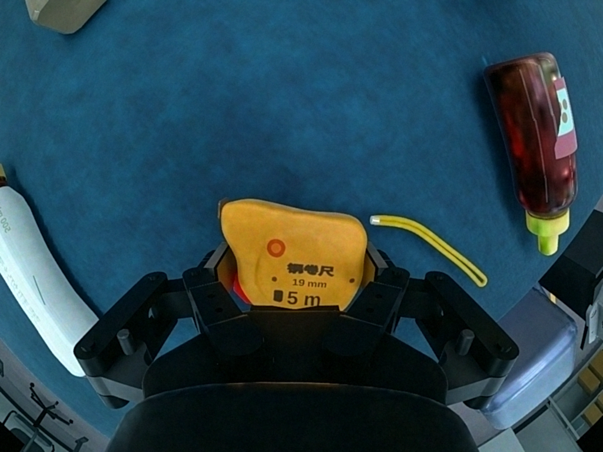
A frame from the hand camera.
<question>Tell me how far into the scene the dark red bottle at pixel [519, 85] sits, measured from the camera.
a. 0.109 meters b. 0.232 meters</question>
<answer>a.</answer>
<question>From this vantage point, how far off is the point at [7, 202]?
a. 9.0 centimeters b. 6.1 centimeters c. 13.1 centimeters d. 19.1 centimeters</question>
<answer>c.</answer>
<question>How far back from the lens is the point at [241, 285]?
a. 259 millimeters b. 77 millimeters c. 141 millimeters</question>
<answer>c.</answer>
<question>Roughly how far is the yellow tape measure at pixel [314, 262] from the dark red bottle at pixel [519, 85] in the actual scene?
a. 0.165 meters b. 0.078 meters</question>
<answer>a.</answer>
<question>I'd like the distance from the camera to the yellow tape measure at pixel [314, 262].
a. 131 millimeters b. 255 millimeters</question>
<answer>a.</answer>
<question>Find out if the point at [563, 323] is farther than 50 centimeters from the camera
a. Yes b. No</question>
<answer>b.</answer>
